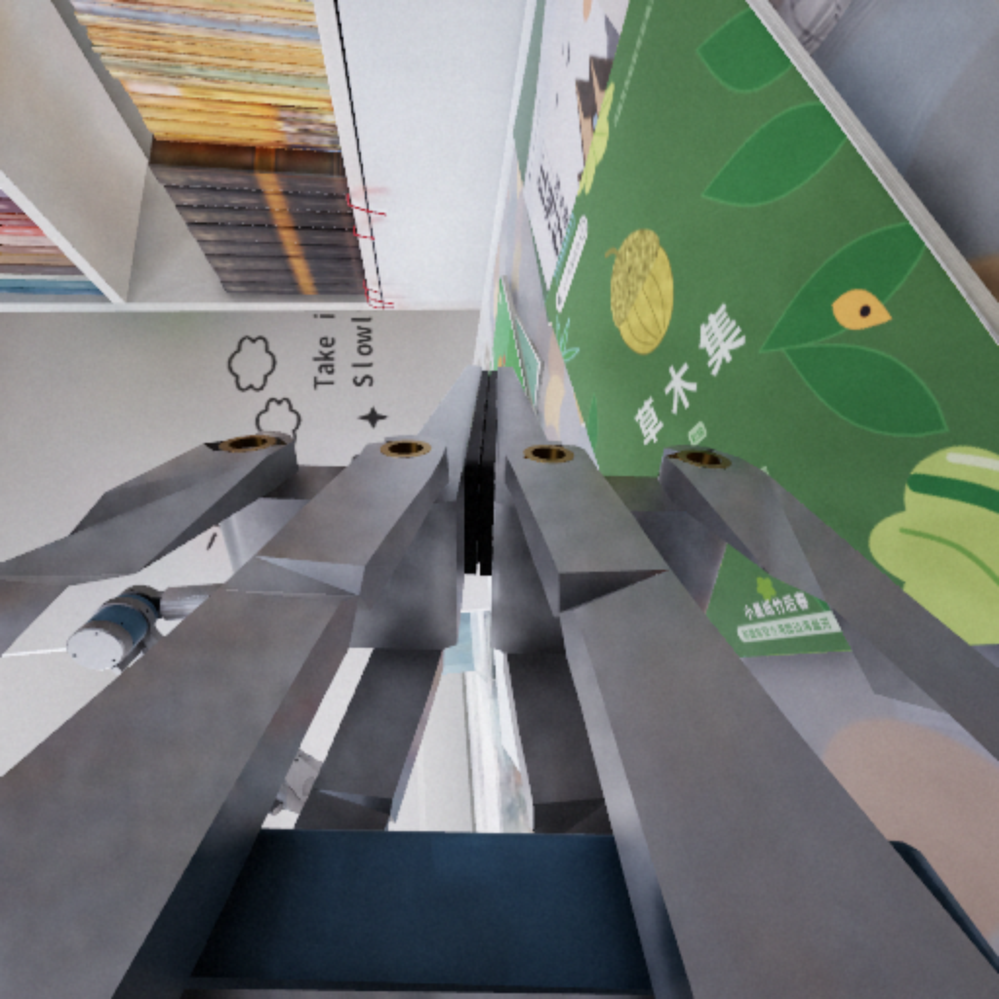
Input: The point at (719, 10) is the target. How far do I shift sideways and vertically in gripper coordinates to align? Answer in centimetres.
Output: 6.3 cm right; 9.9 cm up
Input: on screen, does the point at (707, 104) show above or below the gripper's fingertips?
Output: above
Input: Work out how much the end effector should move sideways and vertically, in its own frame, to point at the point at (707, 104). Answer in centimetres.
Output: 6.4 cm right; 8.0 cm up
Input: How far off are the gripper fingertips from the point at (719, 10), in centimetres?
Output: 12.4 cm
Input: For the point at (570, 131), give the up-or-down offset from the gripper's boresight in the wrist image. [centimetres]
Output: 10.7 cm up
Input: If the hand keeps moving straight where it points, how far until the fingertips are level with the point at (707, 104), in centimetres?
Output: 4.0 cm
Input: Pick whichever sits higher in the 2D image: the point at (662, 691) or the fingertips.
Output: the fingertips
